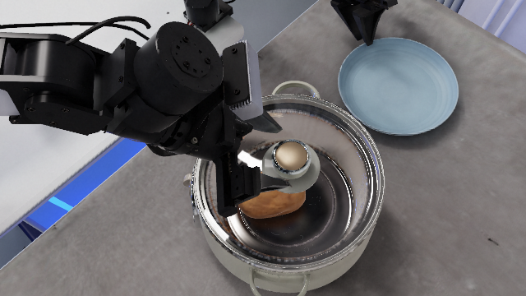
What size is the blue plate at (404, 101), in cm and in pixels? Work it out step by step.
Real size ≈ 19.7 cm
Edges: (338, 86), (458, 86)
Size in pixels = 458 - 338 = 120 px
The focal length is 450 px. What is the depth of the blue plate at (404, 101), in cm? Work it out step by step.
Distance = focal length * real size / size in pixels = 450 * 19.7 / 120 = 73.9 cm
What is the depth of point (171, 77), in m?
0.322
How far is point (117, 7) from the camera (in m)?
0.868
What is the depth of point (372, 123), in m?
0.741
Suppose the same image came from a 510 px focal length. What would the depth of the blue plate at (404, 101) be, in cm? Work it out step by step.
Distance = focal length * real size / size in pixels = 510 * 19.7 / 120 = 83.7 cm
